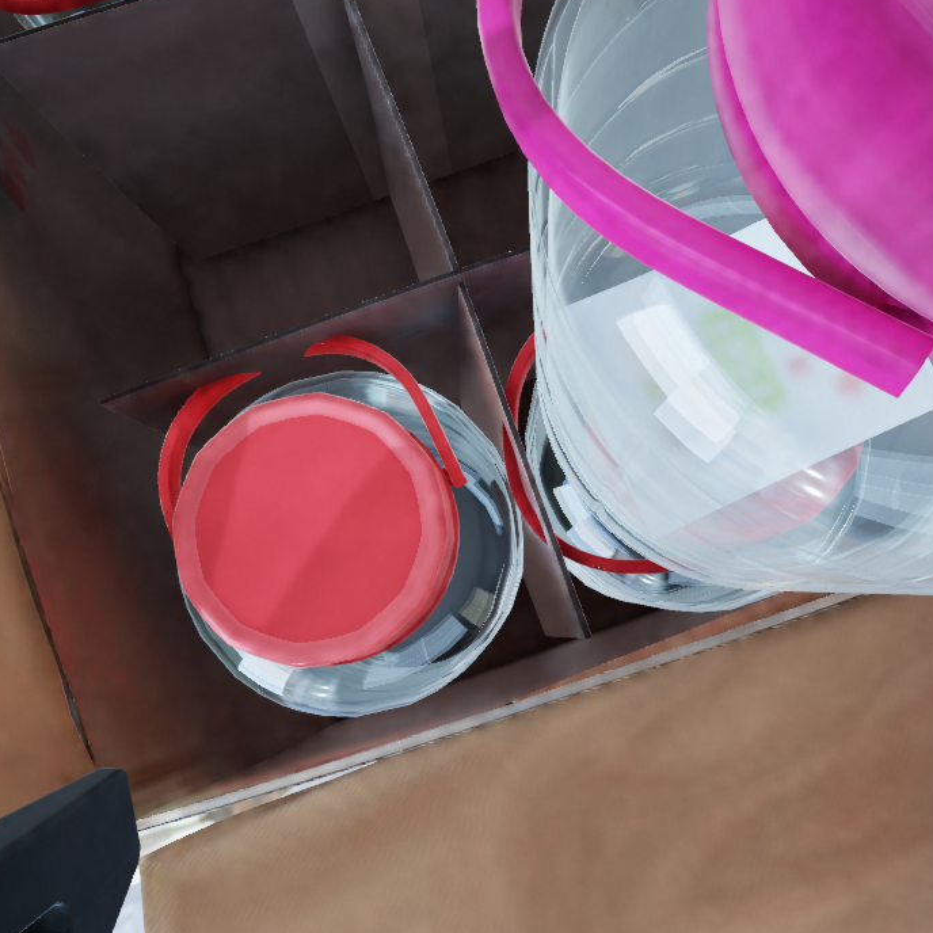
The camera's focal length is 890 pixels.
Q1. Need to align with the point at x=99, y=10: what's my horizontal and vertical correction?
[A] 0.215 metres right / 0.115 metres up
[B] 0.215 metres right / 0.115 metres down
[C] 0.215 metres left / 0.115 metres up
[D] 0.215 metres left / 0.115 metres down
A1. [C] 0.215 metres left / 0.115 metres up

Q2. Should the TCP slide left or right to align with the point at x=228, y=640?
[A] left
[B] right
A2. [A] left

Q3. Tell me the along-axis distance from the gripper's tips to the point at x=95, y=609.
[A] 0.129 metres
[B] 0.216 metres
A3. [B] 0.216 metres

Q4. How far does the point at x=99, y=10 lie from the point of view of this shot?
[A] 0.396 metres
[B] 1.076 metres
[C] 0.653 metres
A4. [A] 0.396 metres

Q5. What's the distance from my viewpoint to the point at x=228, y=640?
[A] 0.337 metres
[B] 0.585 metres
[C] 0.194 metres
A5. [A] 0.337 metres

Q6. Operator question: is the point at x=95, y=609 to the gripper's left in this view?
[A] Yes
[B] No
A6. [A] Yes

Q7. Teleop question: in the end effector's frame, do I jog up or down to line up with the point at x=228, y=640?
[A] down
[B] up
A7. [A] down

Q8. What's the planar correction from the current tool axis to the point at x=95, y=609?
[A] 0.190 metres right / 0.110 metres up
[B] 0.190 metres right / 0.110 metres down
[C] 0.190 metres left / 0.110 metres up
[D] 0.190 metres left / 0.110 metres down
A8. [D] 0.190 metres left / 0.110 metres down

